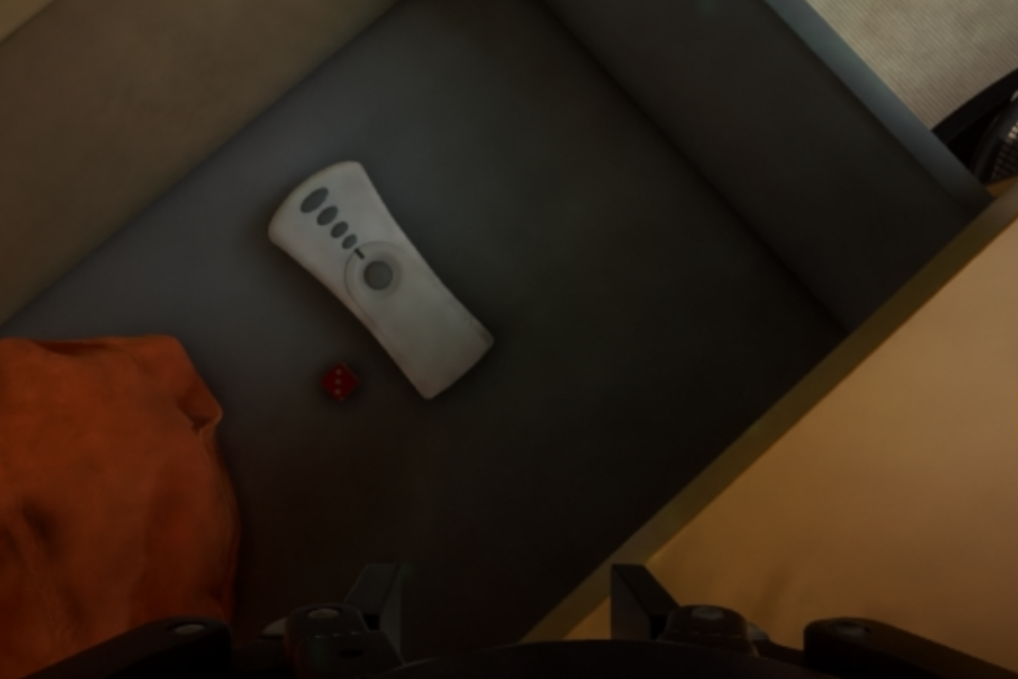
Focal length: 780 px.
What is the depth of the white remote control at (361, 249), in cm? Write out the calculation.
Physical span ≈ 13.0 cm
Opposite edges: (299, 185), (473, 365)
Apparent span = √((473 − 299)² + (365 − 185)²) = 250 px
Depth = focal length × physical span / apparent span = 780 × 13.0 / 250 = 40.6 cm
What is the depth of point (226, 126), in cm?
43.0
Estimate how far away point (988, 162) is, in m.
0.52
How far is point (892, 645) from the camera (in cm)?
10.5
